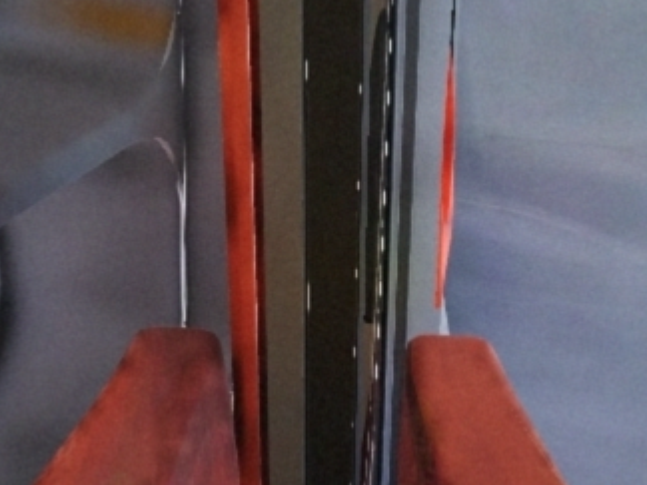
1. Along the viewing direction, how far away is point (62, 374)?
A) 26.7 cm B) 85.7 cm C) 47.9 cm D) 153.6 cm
A) 26.7 cm
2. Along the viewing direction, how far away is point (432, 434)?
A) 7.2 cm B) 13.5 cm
A) 7.2 cm
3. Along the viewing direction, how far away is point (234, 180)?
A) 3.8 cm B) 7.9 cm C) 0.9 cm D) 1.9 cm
B) 7.9 cm
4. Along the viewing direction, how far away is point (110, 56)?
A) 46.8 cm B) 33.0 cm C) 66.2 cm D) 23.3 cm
D) 23.3 cm
